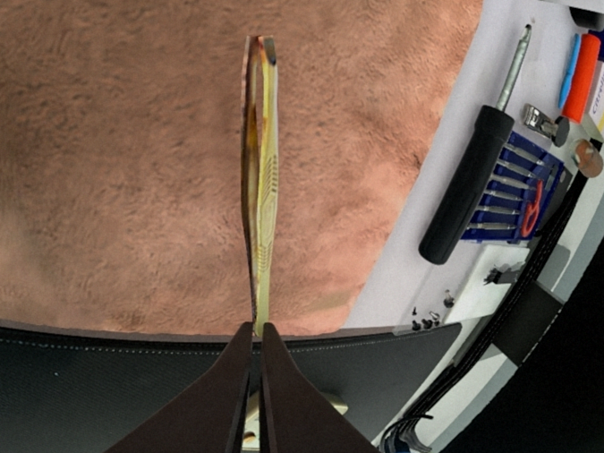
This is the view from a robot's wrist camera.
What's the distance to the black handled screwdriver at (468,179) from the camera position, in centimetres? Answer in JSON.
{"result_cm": 15.8}
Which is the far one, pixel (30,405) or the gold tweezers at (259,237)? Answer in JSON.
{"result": "pixel (30,405)"}
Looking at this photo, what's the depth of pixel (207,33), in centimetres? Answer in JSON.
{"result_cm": 8.7}
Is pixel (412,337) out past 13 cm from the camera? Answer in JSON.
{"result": true}
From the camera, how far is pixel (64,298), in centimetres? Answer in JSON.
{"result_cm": 10.3}
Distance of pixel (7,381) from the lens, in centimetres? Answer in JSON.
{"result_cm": 11.0}
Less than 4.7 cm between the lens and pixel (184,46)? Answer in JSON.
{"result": false}
